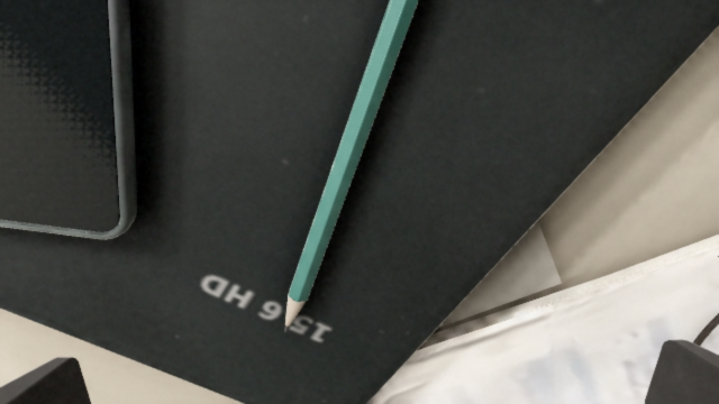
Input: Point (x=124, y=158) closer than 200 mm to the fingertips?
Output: yes
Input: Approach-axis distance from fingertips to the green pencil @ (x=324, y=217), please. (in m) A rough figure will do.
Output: 0.09 m
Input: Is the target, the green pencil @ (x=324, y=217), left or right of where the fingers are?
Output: left
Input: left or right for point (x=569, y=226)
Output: right
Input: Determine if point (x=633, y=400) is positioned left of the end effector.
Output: no
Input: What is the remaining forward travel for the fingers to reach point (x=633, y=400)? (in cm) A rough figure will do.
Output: 12 cm
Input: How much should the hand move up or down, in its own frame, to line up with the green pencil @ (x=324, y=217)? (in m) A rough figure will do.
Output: down: 0.02 m
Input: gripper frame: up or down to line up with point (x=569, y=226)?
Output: down
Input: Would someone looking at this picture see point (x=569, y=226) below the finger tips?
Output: no
